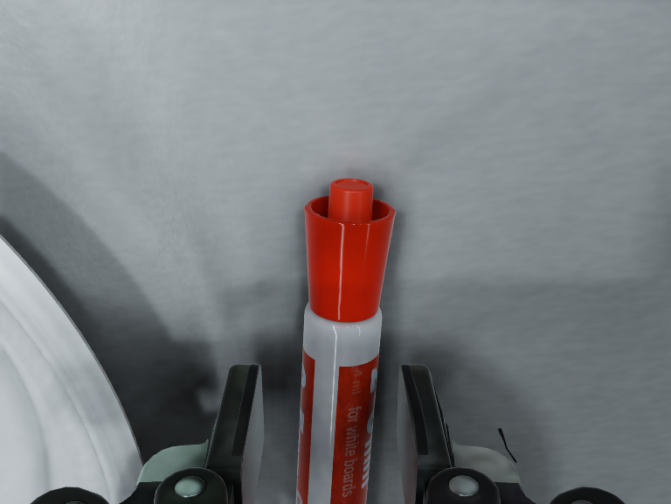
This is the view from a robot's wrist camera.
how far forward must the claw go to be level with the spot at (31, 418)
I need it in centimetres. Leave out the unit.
0.8

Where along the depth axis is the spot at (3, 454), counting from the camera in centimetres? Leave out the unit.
18.0

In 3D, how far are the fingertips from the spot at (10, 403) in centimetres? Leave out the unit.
8.0

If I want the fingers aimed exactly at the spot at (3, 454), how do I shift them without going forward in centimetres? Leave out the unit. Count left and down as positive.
[+8.4, +2.3]

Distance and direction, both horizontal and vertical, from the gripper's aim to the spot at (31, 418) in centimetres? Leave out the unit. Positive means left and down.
[+7.5, +1.1]

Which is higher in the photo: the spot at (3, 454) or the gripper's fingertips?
the gripper's fingertips

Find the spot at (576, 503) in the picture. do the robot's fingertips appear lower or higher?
higher

